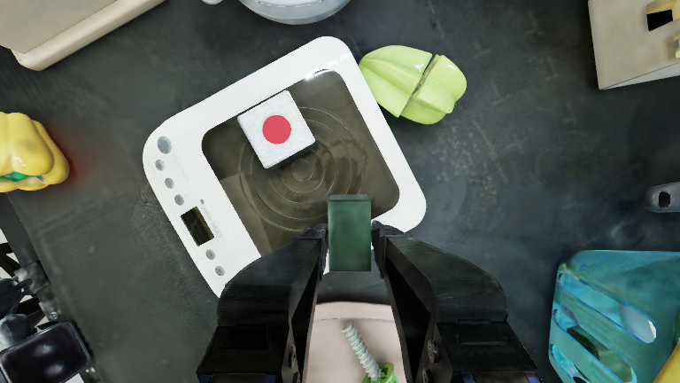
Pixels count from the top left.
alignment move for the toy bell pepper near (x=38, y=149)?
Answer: Roughly 8.9 inches left and 1.1 inches up.
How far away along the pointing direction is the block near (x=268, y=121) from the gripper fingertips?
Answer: 1.7 inches more.
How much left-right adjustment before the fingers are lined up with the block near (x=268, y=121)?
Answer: Roughly 2.0 inches left for the block near (x=268, y=121).
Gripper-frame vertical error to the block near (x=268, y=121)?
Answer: Looks like 2.0 inches up.
